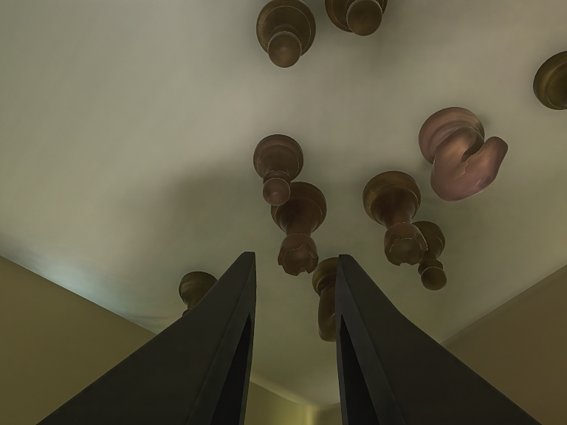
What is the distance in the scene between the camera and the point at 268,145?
119mm

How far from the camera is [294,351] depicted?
172mm

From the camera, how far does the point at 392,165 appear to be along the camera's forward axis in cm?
12.6

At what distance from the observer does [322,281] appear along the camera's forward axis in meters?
0.141

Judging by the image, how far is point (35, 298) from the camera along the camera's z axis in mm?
148

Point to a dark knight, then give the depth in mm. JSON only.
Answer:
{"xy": [452, 160], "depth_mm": 107}

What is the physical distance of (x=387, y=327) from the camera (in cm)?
7.7

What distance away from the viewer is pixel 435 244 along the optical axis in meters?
0.132

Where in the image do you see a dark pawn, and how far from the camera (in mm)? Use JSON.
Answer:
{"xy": [281, 31], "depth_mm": 93}

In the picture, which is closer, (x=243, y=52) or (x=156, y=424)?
(x=156, y=424)

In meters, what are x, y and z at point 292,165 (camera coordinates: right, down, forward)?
(0.002, -0.012, 0.119)

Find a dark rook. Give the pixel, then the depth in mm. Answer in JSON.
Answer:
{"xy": [303, 223], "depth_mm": 121}

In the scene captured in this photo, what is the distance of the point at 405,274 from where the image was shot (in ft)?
0.485

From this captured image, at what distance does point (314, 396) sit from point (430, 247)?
89 mm

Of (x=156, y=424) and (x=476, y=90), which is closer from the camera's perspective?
(x=156, y=424)

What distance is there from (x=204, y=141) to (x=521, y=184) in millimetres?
85

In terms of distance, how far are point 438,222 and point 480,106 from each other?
3.5 centimetres

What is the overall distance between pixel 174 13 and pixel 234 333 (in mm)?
71

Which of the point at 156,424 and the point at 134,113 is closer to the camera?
the point at 156,424

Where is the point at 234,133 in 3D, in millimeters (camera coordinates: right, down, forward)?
(-13, -20, 122)
